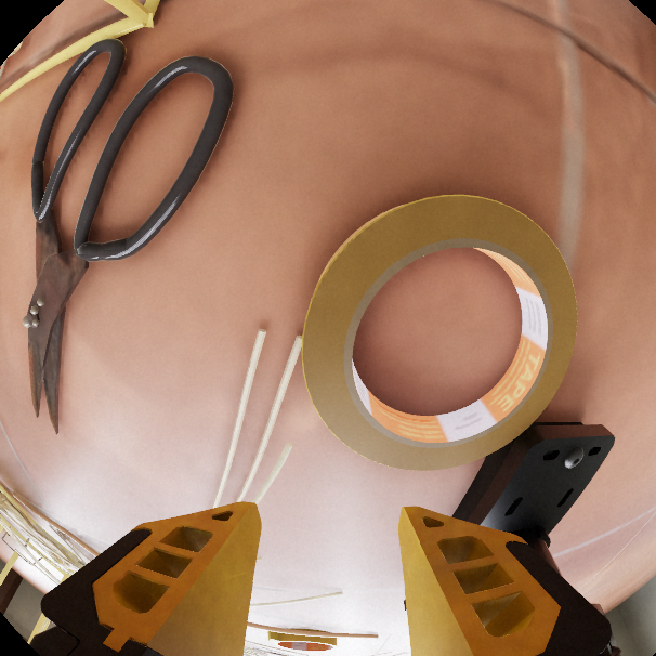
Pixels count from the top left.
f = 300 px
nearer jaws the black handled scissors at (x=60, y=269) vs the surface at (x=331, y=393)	surface at (x=331, y=393)
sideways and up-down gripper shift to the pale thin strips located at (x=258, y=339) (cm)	left 2.7, up 4.3
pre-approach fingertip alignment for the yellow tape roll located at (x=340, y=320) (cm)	right 0.4, up 5.5
